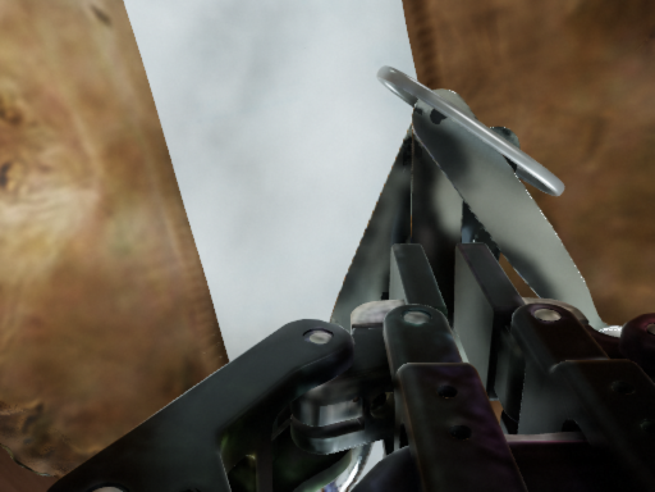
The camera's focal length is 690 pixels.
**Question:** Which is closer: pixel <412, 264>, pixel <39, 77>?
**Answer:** pixel <412, 264>

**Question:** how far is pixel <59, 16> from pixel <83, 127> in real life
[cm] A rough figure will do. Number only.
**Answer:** 3

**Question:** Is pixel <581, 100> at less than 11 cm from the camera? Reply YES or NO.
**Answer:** NO

